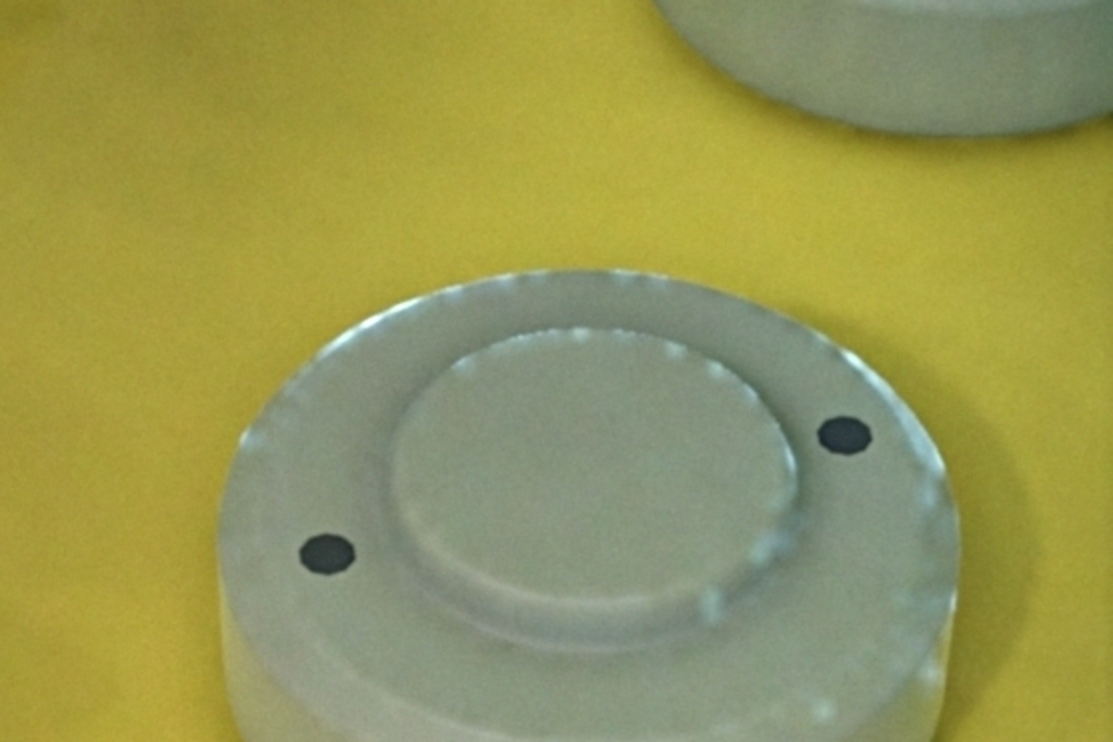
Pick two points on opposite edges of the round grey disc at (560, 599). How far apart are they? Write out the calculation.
Real span ≈ 8.9 cm
Endpoints: (220, 599), (954, 599)
Span in pixels = 954 - 220 = 734 px
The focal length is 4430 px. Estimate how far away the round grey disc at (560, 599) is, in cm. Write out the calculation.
Distance from the camera = focal length × real span / span in pixels = 4430 × 8.9 / 734 = 53.7 cm
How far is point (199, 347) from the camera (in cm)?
60.4
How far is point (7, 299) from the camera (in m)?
0.611
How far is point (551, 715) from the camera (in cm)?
51.9
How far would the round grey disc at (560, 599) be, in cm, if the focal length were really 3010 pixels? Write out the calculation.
Distance from the camera = focal length × real span / span in pixels = 3010 × 8.9 / 734 = 36.5 cm
